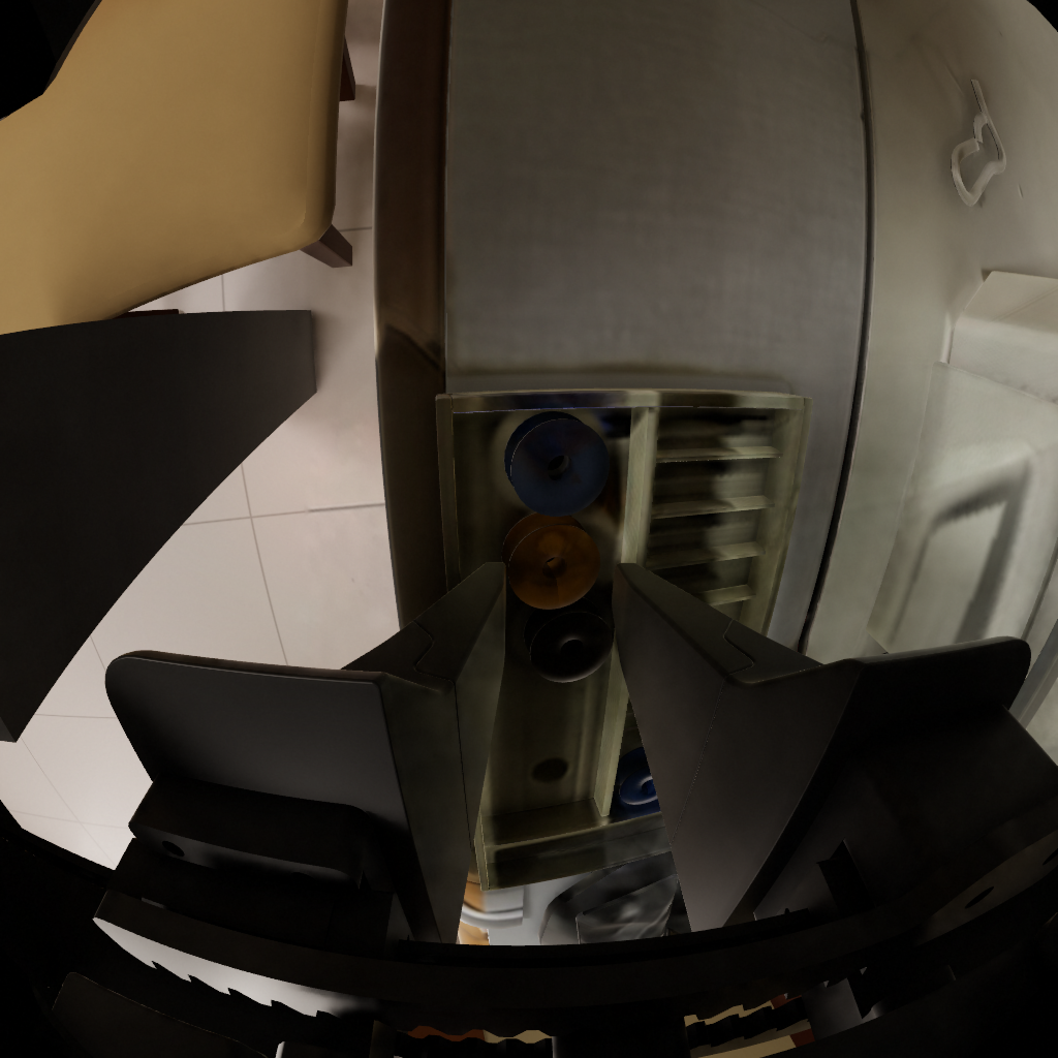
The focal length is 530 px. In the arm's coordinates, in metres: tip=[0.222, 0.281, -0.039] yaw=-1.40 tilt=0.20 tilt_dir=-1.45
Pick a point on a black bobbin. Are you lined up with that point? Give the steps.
Black bobbin: at (580, 647)
Going straight down, the gripper lands at: (542, 555)
Error right in the picture ≈ 0.008 m
Error up in the picture ≈ -0.023 m
Picture right, in the arm's axes = (cos(yaw), sin(yaw)) = (cos(-1.40), sin(-1.40)) = (0.170, -0.985)
Picture up, in the arm's axes = (-sin(yaw), cos(yaw)) = (0.985, 0.170)
Move = error right × picture right + error up × picture up = 0.008 × (0.170, -0.985) + (-0.023) × (0.985, 0.170) = (-0.021, -0.012) m
Goal = tip + move = (0.222, 0.281) + (-0.021, -0.012) = (0.201, 0.269) m
Length of the move = √((-0.021)² + (-0.012)²) = 0.024 m
Lined up (within 0.02 m)? 0.024 ≥ 0.02, so no
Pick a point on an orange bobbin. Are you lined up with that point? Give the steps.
Orange bobbin: at (570, 569)
Going straight down, the gripper lands at: (542, 555)
Error right in the picture ≈ 0.004 m
Error up in the picture ≈ 0.001 m
Picture right, in the arm's axes = (cos(yaw), sin(yaw)) = (cos(-1.40), sin(-1.40)) = (0.170, -0.985)
Picture up, in the arm's axes = (-sin(yaw), cos(yaw)) = (0.985, 0.170)
Move = error right × picture right + error up × picture up = 0.004 × (0.170, -0.985) + 0.001 × (0.985, 0.170) = (0.002, -0.004) m
Goal = tip + move = (0.222, 0.281) + (0.002, -0.004) = (0.224, 0.277) m
Length of the move = √(0.002² + (-0.004)²) = 0.004 m
Lined up (within 0.02 m)? 0.004 < 0.02, so yes
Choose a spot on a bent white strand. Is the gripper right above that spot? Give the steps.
Bent white strand: at (960, 153)
Going straight down, the gripper lands at: (542, 555)
Error right in the picture ≈ 0.137 m
Error up in the picture ≈ 0.130 m
Picture right, in the arm's axes = (cos(yaw), sin(yaw)) = (cos(-1.40), sin(-1.40)) = (0.170, -0.985)
Picture up, in the arm's axes = (-sin(yaw), cos(yaw)) = (0.985, 0.170)
Move = error right × picture right + error up × picture up = 0.137 × (0.170, -0.985) + 0.130 × (0.985, 0.170) = (0.151, -0.113) m
Goal = tip + move = (0.222, 0.281) + (0.151, -0.113) = (0.373, 0.168) m
Length of the move = √(0.151² + (-0.113)²) = 0.189 m
Lined up (within 0.02 m)? 0.189 ≥ 0.02, so no
